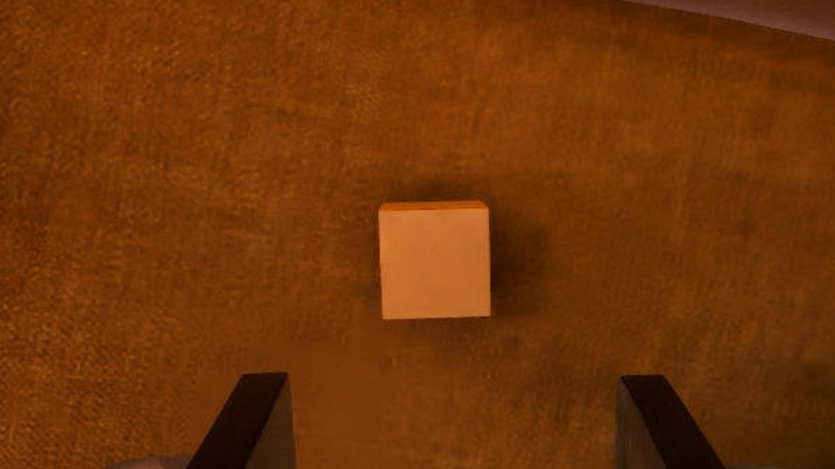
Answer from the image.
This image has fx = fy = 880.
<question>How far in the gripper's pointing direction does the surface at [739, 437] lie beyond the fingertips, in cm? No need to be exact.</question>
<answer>9 centimeters</answer>
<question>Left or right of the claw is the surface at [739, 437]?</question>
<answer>right</answer>
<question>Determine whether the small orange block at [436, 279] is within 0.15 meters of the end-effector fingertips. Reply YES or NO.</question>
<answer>YES</answer>
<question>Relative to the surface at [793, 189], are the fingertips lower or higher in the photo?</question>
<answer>lower</answer>
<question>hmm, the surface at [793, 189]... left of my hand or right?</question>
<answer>right</answer>
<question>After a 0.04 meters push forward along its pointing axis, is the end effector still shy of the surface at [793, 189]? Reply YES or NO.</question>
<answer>YES</answer>
